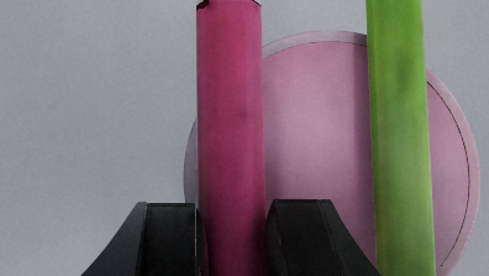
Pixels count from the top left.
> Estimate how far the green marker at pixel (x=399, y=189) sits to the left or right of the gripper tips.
Should be 41mm to the right.
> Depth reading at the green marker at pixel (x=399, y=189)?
Roughly 137mm from the viewpoint.
